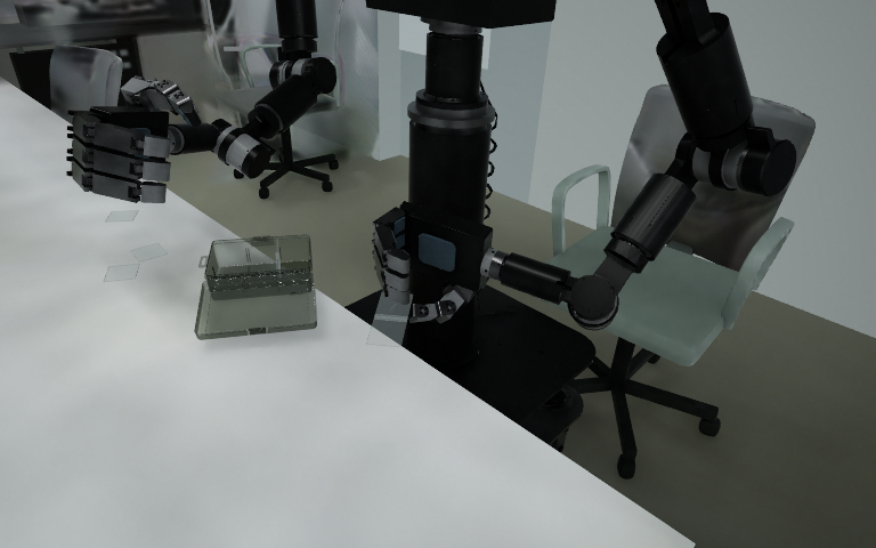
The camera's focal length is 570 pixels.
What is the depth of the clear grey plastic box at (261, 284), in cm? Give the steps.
Physical span ≈ 16.8 cm
Opposite edges: (201, 290), (314, 280)
Span in the image = sqrt((314 - 201)^2 + (290 - 280)^2) = 113 px
Depth = focal length * physical span / span in the image = 570 * 16.8 / 113 = 84.7 cm
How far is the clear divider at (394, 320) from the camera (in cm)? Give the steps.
Physical span ≈ 4.9 cm
Opposite edges: (374, 315), (406, 323)
Span in the image = sqrt((406 - 374)^2 + (323 - 315)^2) = 33 px
Depth = focal length * physical span / span in the image = 570 * 4.9 / 33 = 84.6 cm
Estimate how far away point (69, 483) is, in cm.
59.9
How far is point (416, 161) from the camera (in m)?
1.075
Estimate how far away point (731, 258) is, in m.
1.624
